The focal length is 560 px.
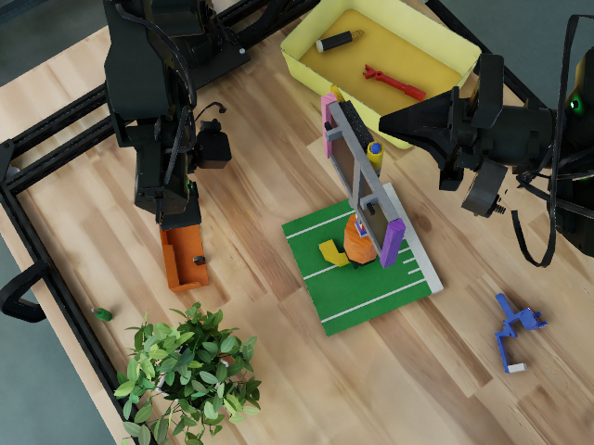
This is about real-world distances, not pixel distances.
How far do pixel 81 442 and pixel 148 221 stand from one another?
0.947 metres

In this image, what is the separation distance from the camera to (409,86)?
0.859 meters

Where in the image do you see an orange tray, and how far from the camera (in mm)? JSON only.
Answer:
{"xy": [187, 255], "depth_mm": 807}

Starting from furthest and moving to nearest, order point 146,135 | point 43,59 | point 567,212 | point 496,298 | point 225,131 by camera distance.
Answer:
point 43,59 > point 225,131 > point 496,298 > point 146,135 > point 567,212

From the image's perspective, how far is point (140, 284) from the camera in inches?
31.50

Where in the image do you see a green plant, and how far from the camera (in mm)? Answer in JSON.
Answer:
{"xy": [186, 370], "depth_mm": 608}

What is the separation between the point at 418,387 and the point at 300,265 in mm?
224

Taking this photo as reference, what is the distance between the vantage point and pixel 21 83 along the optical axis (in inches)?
36.45

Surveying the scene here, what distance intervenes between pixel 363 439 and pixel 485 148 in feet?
1.343

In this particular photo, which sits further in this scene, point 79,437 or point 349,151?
point 79,437

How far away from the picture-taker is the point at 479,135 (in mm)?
517

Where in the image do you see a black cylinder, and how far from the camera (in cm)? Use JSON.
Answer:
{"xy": [340, 37], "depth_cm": 89.7}

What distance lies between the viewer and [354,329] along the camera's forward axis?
76.2 cm

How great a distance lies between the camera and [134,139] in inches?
24.03

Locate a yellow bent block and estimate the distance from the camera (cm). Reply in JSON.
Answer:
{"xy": [334, 258], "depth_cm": 76.2}

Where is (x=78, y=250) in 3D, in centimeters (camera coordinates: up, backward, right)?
(-4.1, -82.2, -32.0)

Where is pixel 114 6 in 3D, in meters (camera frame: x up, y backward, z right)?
(0.210, -0.548, -0.178)

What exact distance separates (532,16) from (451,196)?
4.353 feet

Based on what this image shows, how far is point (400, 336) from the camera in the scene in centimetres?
75.5

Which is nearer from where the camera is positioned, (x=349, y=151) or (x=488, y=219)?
(x=349, y=151)

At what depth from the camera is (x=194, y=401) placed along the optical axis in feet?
2.241
